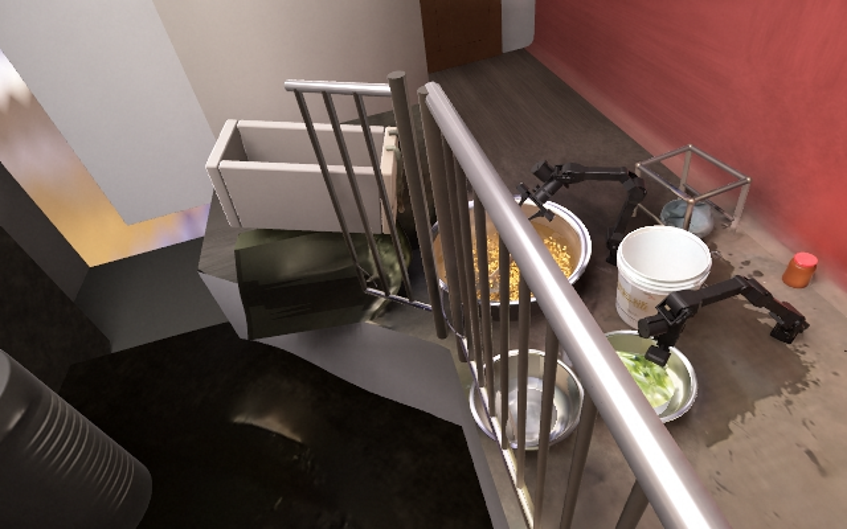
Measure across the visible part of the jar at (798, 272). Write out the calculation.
Real size ≈ 13.3 cm
Edge pixels: (792, 286), (808, 252)
Apparent size = √((808 - 792)² + (286 - 252)²) = 38 px
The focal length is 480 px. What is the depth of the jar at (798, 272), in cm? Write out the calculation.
Distance = focal length · real size / apparent size = 480 · 13.3 / 38 = 168.0 cm
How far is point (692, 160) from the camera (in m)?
2.35
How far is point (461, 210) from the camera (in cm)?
104.5
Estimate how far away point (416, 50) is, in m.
1.71
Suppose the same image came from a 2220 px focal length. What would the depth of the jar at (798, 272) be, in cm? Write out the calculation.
Distance = focal length · real size / apparent size = 2220 · 13.3 / 38 = 777.0 cm
